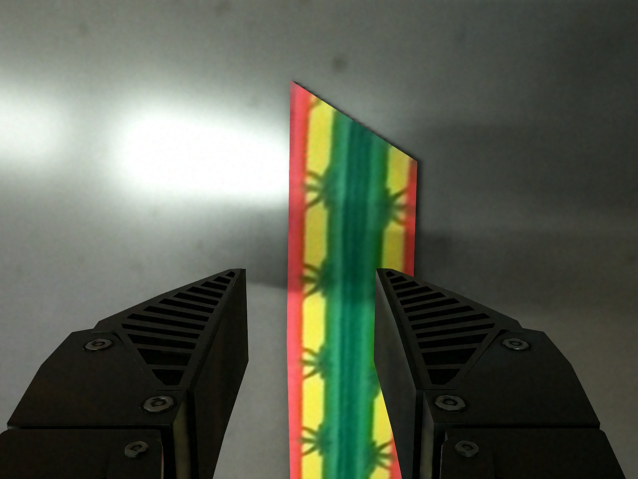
How far does the camera sit from the surface at <68, 113>?
Answer: 19.6 centimeters
How far away does the surface at <617, 39> sit from the point where this was shot?
Answer: 19.0 centimeters
How much distance separates the camera from the surface at <466, 168>?
Answer: 20.1 centimeters
Now determine: the surface at <226, 45> or the surface at <233, 402>, which is farther from the camera?
Answer: the surface at <226, 45>
How far apart are the surface at <226, 45> and the surface at <396, 54> in real space, point to point?
Answer: 5.7 centimeters
Would you say the surface at <396, 54> lies more than 34 centimeters from where the camera is?
Answer: nope
What is the distance between the camera and the surface at <384, 196>?
Answer: 20.0 centimeters
